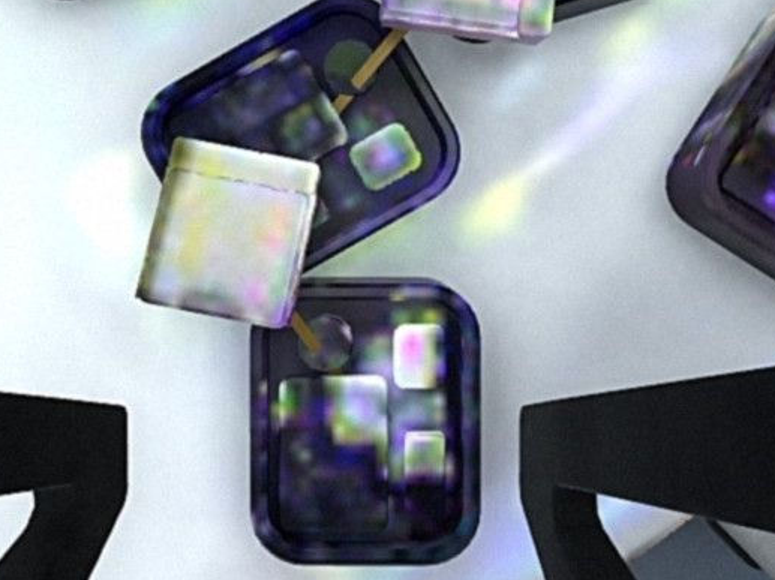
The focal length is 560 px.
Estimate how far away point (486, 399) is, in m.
0.11
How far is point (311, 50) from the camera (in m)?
0.10
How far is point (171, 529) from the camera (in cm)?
10.9
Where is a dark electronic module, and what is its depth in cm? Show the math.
Location: (384, 489)
Edge pixels: (223, 145), (436, 564)
Span in pixels = sqrt((436 - 223)**2 + (564 - 145)**2) = 470 px
Real span ~ 8.0 cm
Depth = focal length * real span / span in pixels = 560 * 8.0 / 470 = 9.5 cm
